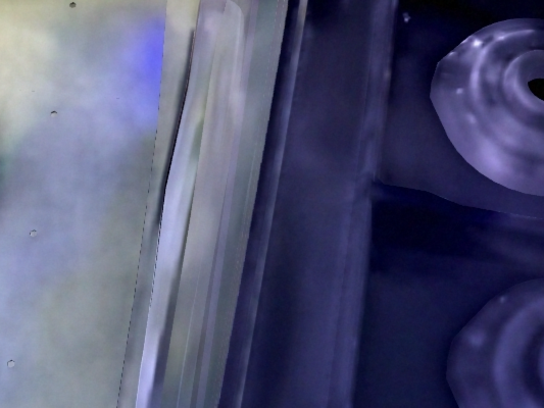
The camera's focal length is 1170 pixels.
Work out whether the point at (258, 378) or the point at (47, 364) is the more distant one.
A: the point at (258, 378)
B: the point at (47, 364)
B: the point at (47, 364)

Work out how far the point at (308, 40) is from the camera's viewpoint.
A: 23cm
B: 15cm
A: 23cm

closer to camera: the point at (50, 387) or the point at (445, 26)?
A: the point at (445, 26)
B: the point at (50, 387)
A: the point at (445, 26)

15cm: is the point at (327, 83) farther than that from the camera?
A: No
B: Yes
B: Yes

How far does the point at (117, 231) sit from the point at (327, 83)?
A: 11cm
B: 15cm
B: 15cm

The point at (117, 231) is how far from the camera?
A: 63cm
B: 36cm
B: 36cm

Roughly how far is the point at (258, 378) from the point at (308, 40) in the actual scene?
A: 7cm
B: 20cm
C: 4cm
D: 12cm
A: 7cm

